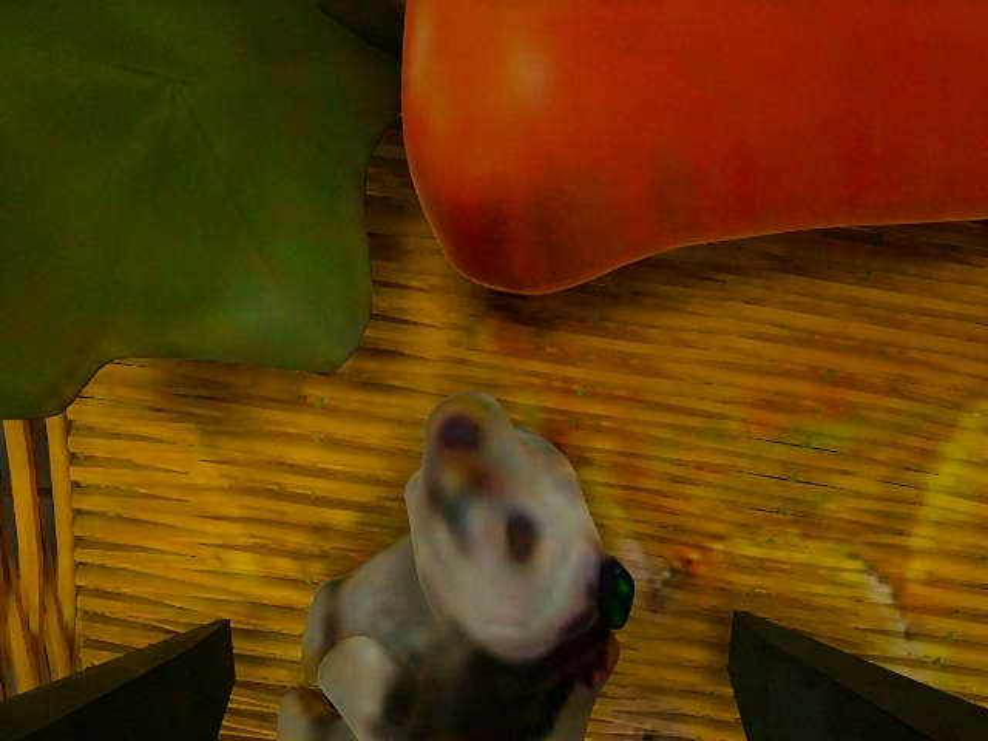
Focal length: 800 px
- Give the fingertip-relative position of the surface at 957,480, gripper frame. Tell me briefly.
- 73 mm right, 19 mm up and 11 mm forward.
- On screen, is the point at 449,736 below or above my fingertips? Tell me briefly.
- The point at 449,736 appears below the fingertips in the image.
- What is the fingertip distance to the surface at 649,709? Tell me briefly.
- Estimated at 43 mm.
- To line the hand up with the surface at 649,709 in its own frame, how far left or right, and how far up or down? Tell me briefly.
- Move 29 mm right and 26 mm down.
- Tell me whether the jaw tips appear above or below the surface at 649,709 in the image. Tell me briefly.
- In the image, the jaw tips are above the surface at 649,709.
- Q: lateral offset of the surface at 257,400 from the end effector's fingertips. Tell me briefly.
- My estimate is 33 mm left.
